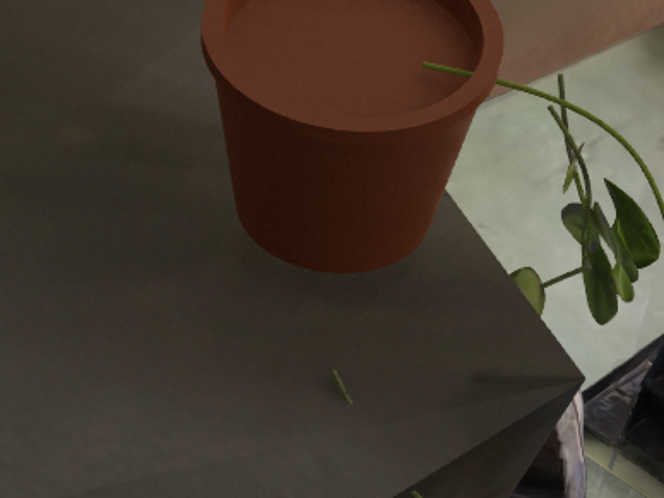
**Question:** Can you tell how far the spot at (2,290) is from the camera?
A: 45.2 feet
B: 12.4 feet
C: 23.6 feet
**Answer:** B: 12.4 feet

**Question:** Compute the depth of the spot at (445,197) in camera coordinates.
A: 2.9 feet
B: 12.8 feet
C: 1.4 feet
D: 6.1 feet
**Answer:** B: 12.8 feet

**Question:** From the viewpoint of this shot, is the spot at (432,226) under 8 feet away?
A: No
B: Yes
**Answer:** A: No

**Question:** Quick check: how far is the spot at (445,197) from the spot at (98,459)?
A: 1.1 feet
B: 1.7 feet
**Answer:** A: 1.1 feet

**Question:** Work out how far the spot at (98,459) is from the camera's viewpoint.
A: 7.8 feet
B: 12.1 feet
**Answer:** B: 12.1 feet

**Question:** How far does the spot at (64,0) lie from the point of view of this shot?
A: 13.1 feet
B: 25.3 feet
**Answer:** A: 13.1 feet

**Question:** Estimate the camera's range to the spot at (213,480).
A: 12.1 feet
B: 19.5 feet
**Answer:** A: 12.1 feet

